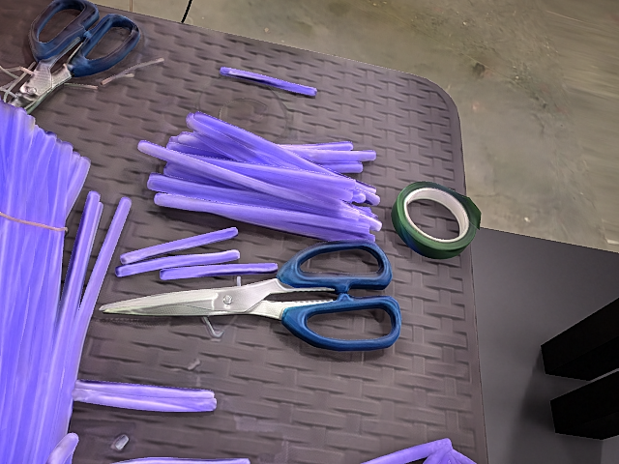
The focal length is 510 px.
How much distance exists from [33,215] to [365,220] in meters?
0.20

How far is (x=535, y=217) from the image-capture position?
1.37 m

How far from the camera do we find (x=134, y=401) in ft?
0.88

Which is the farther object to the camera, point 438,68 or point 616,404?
point 438,68

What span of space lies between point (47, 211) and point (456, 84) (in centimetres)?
152.9

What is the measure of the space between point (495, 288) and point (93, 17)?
772 millimetres

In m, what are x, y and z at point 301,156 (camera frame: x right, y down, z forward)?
(-0.006, -0.056, 0.371)

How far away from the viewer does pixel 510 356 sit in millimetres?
850

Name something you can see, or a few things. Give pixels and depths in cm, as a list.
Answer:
- blue handled scissors [344,302]: 31.7 cm

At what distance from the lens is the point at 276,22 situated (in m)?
1.61

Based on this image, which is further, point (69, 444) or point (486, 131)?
point (486, 131)

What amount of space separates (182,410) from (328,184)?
0.17 m

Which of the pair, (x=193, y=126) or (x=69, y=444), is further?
(x=193, y=126)

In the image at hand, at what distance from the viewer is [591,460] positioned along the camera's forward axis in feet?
2.56

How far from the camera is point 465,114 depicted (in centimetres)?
154.7

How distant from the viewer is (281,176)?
34.0cm

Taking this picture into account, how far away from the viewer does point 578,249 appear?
1005 mm

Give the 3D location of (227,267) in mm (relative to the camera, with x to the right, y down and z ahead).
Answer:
(-52, 22, 320)
